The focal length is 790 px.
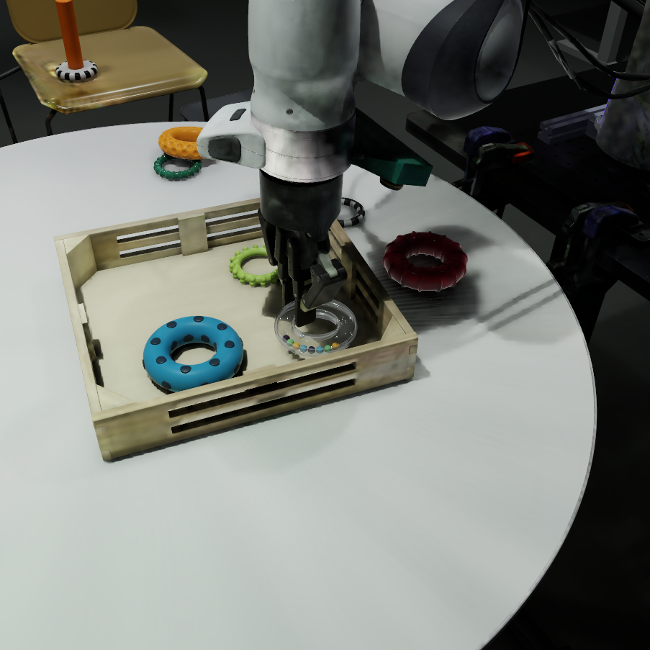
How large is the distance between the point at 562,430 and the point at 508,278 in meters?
0.23

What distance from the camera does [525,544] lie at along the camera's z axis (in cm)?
63.2

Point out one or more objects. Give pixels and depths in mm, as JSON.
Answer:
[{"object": "green donut toy", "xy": [253, 279], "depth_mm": 862}, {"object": "blue donut toy", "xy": [172, 338], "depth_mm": 771}, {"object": "red donut toy", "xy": [456, 268], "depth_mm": 865}, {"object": "stacking post", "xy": [87, 68], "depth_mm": 2019}]

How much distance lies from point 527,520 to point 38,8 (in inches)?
81.69

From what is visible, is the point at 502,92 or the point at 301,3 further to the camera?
the point at 502,92

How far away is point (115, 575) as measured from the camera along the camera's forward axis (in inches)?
23.83

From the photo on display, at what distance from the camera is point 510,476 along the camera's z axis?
0.68m

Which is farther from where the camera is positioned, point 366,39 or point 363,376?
point 363,376

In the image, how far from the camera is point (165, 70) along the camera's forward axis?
2080 millimetres

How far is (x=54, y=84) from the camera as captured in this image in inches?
78.36

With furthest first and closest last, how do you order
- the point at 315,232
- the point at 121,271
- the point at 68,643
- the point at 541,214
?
1. the point at 541,214
2. the point at 121,271
3. the point at 315,232
4. the point at 68,643

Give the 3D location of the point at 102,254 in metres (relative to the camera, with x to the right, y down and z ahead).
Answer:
(-0.248, -0.079, 0.874)

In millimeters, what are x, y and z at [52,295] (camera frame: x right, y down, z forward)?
(-297, -32, 857)

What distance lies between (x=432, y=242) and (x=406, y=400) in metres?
0.23

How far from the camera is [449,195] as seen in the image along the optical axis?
1.02m

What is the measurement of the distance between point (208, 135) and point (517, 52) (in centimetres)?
26.5

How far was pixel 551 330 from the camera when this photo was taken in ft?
2.71

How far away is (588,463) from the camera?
695mm
